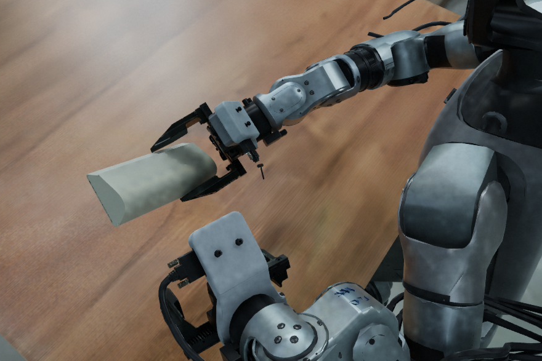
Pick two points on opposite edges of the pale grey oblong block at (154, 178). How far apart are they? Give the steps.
Physical size ≈ 6.6 cm
Edges: (144, 155), (166, 204)
Size in pixels = √((166 - 144)² + (204 - 155)²) = 54 px
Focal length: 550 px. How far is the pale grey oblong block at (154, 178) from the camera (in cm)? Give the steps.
Distance from the camera = focal length × physical size / size in pixels = 550 × 6.6 / 54 = 67.2 cm
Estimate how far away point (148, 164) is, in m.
0.64
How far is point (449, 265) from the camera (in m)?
0.45
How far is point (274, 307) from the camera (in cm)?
42.3
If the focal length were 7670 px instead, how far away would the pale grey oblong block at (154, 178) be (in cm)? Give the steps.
Distance from the camera = focal length × physical size / size in pixels = 7670 × 6.6 / 54 = 937.4 cm
